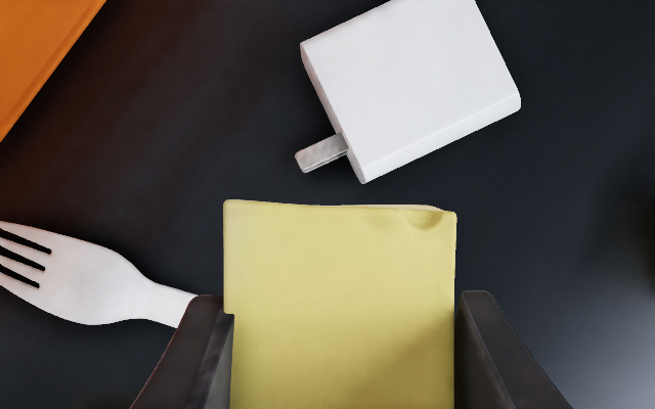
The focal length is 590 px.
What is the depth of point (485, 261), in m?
0.195
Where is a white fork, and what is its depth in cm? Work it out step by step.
Pixel: (88, 277)
Endpoints: (80, 322), (102, 246)
Size in pixels = √((102 − 80)² + (322 − 246)²) = 79 px
Physical size ≈ 2.5 cm
Depth = focal length × physical size / size in pixels = 590 × 2.5 / 79 = 18.7 cm
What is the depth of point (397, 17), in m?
0.168
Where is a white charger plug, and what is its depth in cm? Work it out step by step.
Pixel: (400, 108)
Endpoints: (356, 17), (421, 156)
Size in pixels = √((421 − 356)² + (156 − 17)²) = 153 px
Physical size ≈ 4.4 cm
Depth = focal length × physical size / size in pixels = 590 × 4.4 / 153 = 17.0 cm
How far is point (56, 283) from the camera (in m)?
0.183
